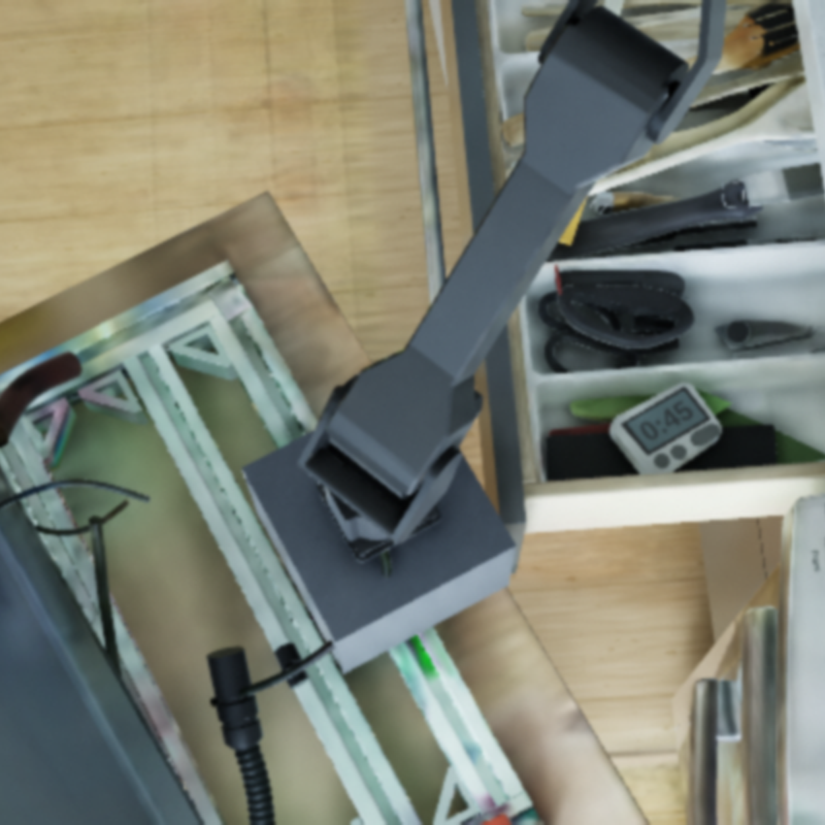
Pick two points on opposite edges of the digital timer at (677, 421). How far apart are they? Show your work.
Real size: about 7.3 cm
Edges: (627, 456), (705, 403)
Apparent size = sqrt((705 - 627)^2 + (456 - 403)^2) = 94 px
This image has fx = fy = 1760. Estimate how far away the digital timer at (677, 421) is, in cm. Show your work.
Depth = focal length * real size / apparent size = 1760 * 7.3 / 94 = 136.7 cm
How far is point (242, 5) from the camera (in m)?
2.37
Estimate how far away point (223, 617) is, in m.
1.36
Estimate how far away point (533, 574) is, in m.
2.10
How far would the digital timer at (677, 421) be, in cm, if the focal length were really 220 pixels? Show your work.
Depth = focal length * real size / apparent size = 220 * 7.3 / 94 = 17.1 cm
